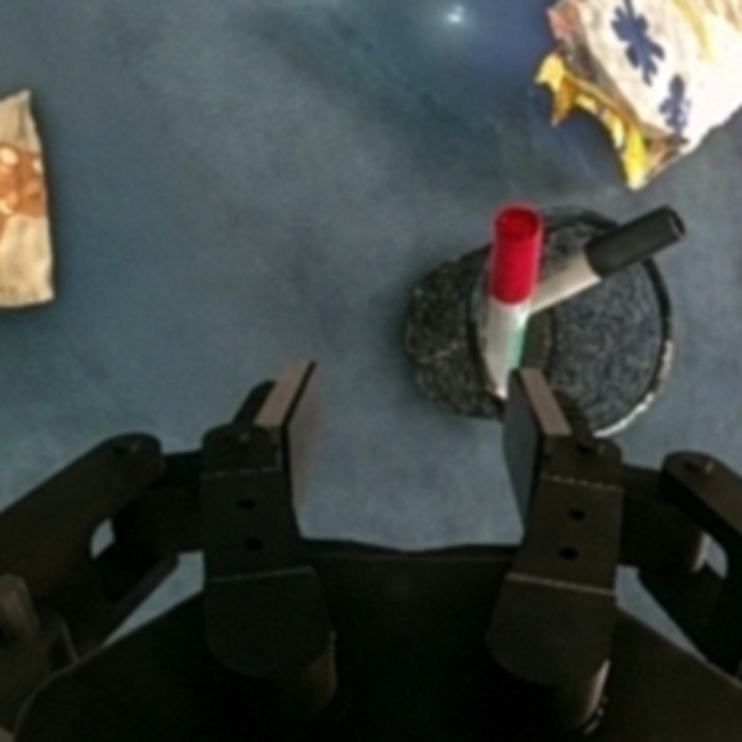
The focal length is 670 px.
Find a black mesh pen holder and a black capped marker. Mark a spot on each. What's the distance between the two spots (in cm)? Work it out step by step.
Black mesh pen holder: pixel (432, 298), depth ≈ 28.8 cm
Black capped marker: pixel (570, 277), depth ≈ 25.1 cm
Difference in the image plane ≈ 5.2 cm
Depth difference = 28.8 - 25.1 = 3.7 cm
Straight-line distance = √(difference in the image plane² + depth difference²) = √(5.2² + 3.7²) = 6.4 cm
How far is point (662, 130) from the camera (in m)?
0.313
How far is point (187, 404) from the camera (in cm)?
29.5
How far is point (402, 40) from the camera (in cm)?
31.9
